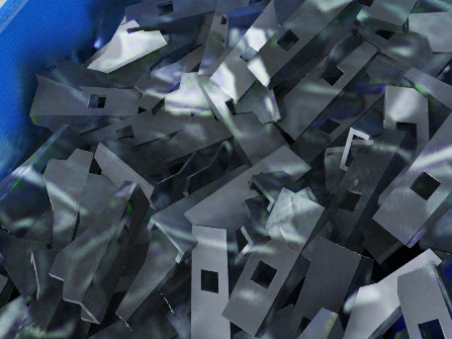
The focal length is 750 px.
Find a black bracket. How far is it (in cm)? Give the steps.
Position in the image: (120, 226)
Opposite edges: (73, 302), (121, 184)
Apparent size = sqrt((121 - 73)^2 + (302 - 184)^2) = 127 px
True size ≈ 4.4 cm
Depth = focal length * true size / apparent size = 750 * 4.4 / 127 = 26.0 cm
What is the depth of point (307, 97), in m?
0.287
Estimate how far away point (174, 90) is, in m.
0.315
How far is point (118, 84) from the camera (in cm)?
32.5
